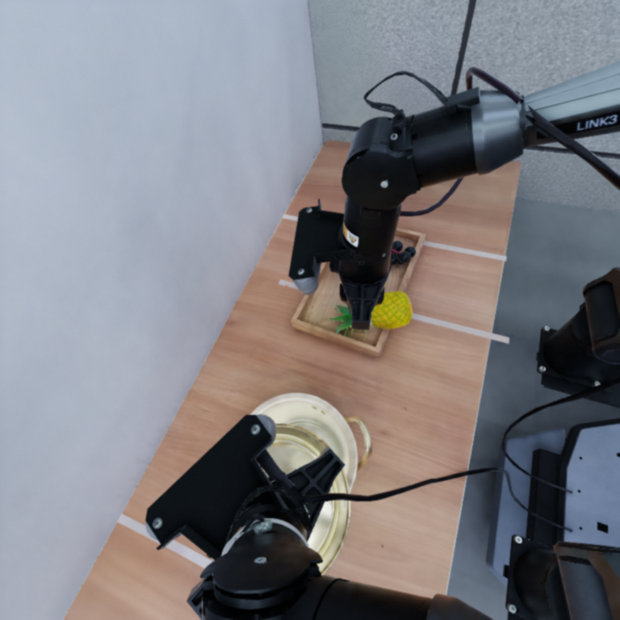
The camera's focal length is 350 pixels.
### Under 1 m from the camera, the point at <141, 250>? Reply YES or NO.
YES

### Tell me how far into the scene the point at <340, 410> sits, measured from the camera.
0.541 m

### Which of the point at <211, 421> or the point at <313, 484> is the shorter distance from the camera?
the point at <313, 484>

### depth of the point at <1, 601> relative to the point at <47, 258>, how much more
0.048 m

